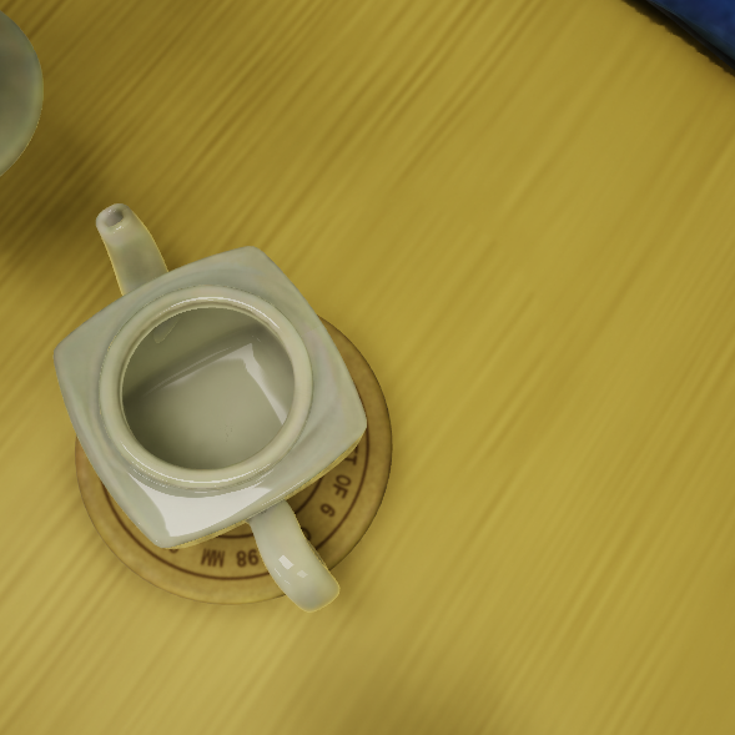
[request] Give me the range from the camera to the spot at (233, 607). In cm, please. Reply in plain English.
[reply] Relative to the camera, the spot at (233, 607) sits at a depth of 27.1 centimetres.
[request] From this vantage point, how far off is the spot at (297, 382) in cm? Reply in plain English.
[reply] The z-distance from the camera to the spot at (297, 382) is 21.4 centimetres.
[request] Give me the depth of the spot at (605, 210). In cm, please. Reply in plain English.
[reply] Seen from the camera, the spot at (605, 210) lies at a depth of 31.4 centimetres.
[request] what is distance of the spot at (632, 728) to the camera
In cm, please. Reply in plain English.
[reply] Looking through the camera, the spot at (632, 728) is about 27.0 centimetres away.
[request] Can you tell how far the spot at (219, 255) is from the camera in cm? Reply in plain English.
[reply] The spot at (219, 255) is at a depth of 22.7 centimetres.
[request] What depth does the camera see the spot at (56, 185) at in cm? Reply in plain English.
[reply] The spot at (56, 185) is at a depth of 30.2 centimetres.
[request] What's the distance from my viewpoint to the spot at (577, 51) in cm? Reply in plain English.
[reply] The z-distance from the camera to the spot at (577, 51) is 33.0 centimetres.
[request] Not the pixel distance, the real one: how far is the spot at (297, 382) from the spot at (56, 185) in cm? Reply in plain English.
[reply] The direct distance between the spot at (297, 382) and the spot at (56, 185) works out to 14.0 centimetres.
